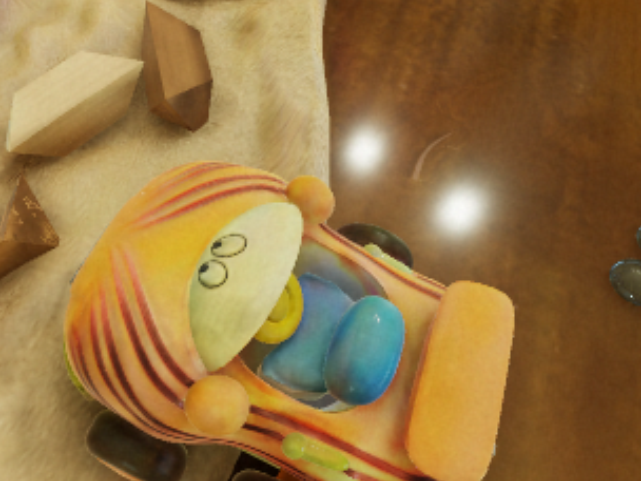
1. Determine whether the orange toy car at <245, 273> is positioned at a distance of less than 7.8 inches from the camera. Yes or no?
Yes.
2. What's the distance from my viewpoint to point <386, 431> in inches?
Roughly 5.5 inches.
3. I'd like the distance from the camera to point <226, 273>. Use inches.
Estimated at 5.1 inches.
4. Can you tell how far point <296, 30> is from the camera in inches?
The camera is 9.3 inches from point <296, 30>.
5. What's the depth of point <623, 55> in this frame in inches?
Its depth is about 11.5 inches.
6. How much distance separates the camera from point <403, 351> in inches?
Roughly 5.9 inches from the viewpoint.
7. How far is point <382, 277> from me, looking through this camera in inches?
Somewhere near 6.2 inches.
